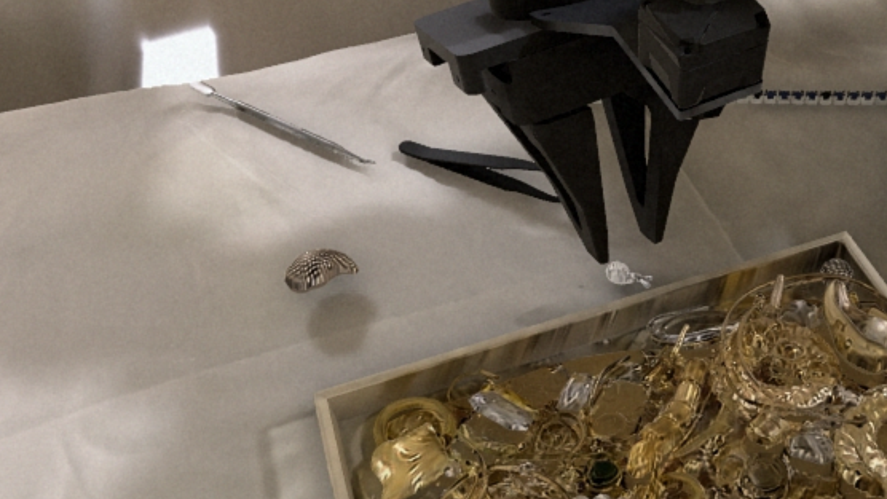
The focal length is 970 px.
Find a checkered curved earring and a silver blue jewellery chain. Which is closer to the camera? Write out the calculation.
Checkered curved earring: at (313, 262), depth ≈ 40.0 cm
Silver blue jewellery chain: at (798, 96), depth ≈ 45.7 cm
Comparison: 40.0 < 45.7
Closer to the camera: checkered curved earring
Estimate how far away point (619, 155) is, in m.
0.38
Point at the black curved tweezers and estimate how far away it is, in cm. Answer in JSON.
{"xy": [471, 166], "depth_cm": 45.4}
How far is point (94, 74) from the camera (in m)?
0.59
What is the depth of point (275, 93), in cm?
51.5
